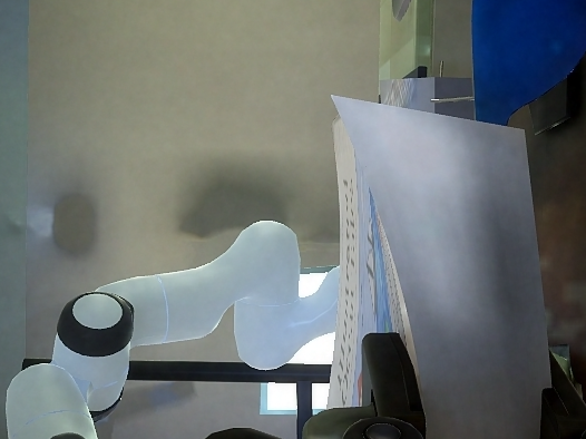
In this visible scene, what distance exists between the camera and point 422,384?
13.9 centimetres

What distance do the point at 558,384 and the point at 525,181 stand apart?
1.38 inches

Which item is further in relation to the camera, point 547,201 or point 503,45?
point 547,201

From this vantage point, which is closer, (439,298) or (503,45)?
(439,298)

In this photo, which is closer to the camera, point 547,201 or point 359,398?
point 359,398

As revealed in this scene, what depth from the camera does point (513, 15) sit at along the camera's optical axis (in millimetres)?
372

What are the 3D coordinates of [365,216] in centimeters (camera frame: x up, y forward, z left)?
(0.1, 24.0, -2.1)

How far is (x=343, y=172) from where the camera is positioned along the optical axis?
1.007 ft

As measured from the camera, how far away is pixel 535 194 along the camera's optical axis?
1.563 ft

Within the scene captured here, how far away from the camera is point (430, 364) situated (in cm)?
13.9

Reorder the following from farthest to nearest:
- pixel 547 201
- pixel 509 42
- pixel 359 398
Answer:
pixel 547 201 > pixel 509 42 > pixel 359 398

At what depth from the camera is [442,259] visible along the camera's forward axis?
0.450 ft

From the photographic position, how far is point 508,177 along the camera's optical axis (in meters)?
0.135

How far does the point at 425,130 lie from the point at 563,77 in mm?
249

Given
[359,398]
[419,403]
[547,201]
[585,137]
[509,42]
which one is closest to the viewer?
[419,403]

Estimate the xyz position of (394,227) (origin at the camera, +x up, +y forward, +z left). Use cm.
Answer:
(-0.1, 13.7, -1.6)

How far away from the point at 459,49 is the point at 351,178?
174.8 cm

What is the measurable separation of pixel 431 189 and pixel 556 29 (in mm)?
258

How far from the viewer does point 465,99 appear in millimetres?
867

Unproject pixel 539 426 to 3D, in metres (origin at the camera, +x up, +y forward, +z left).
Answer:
(-0.034, 0.141, -0.041)

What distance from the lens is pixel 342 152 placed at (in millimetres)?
303
